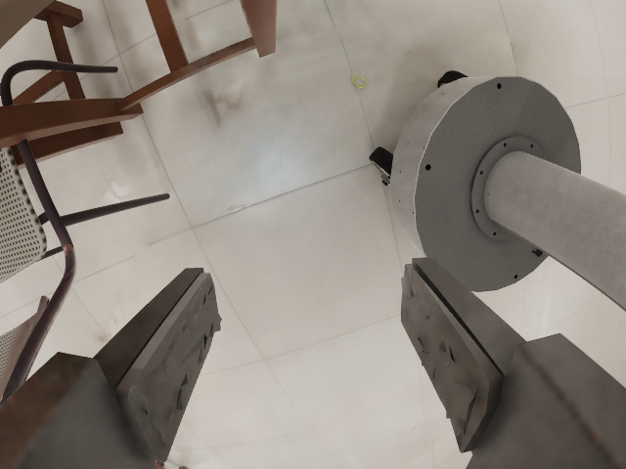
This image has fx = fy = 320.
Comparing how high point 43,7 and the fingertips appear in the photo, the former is higher.
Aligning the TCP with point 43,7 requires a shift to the left.
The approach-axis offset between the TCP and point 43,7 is 9.0cm.
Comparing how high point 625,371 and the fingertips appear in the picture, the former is lower.
